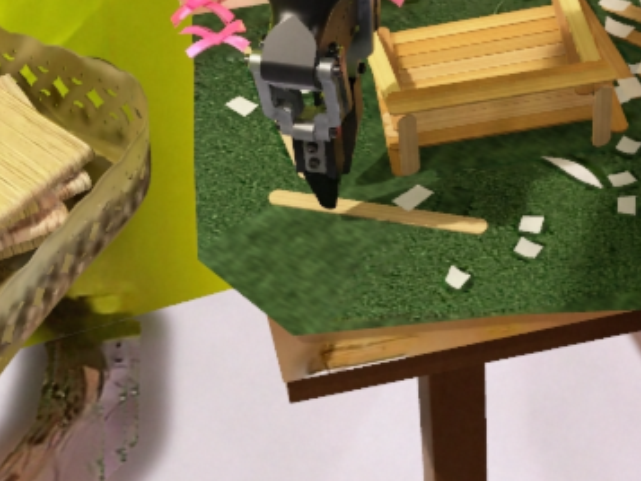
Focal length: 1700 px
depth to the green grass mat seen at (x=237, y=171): 0.857 meters
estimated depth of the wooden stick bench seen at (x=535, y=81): 0.820 meters
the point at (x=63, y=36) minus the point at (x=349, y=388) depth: 0.300 meters
